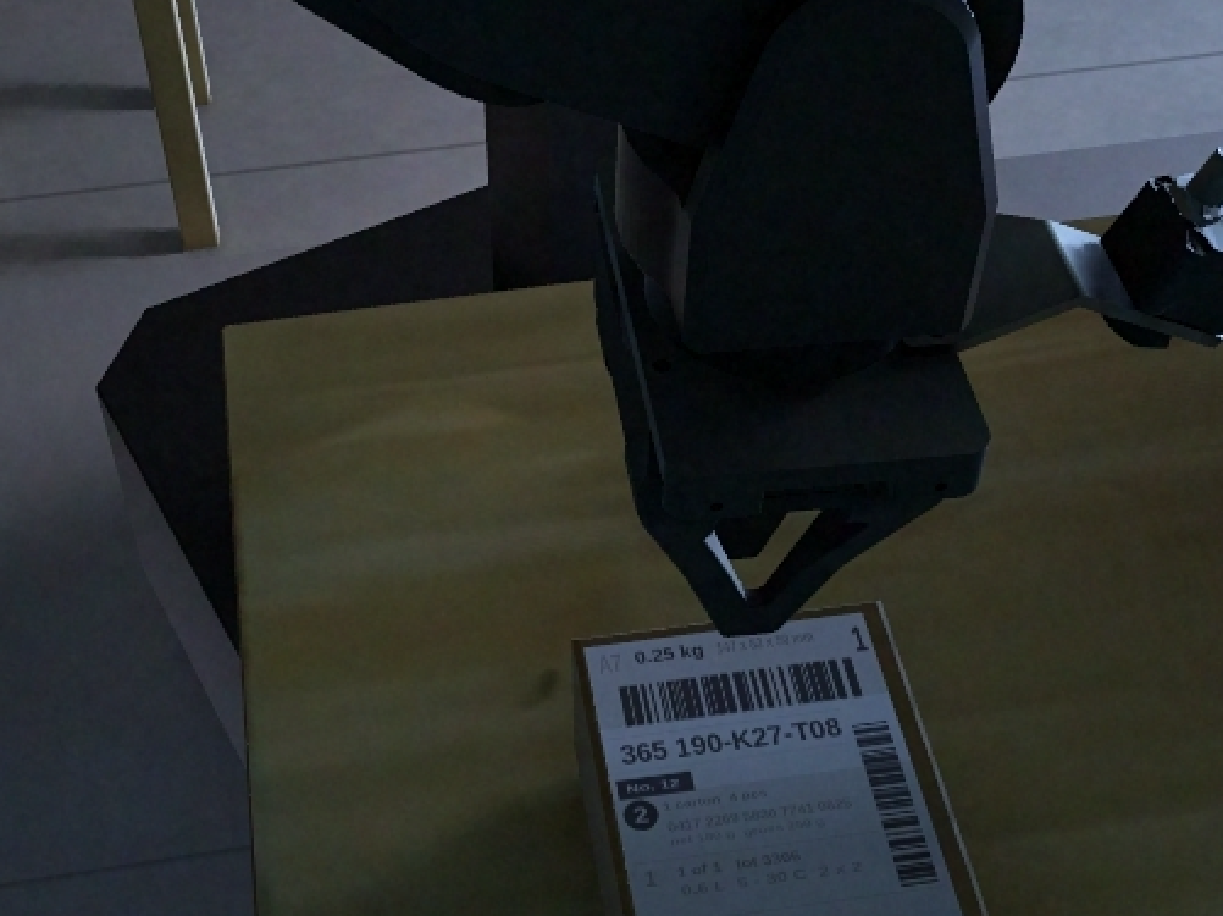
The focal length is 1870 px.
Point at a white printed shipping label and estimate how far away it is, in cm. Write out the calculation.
Pixel: (826, 807)
Opposite edges: (632, 902), (939, 842)
Apparent span = sqrt((939 - 632)^2 + (902 - 842)^2) = 313 px
Physical span: about 7.6 cm
Depth = focal length * physical span / apparent span = 1870 * 7.6 / 313 = 45.4 cm
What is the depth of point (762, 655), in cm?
49.7
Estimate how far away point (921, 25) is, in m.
0.31
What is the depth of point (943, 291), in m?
0.35
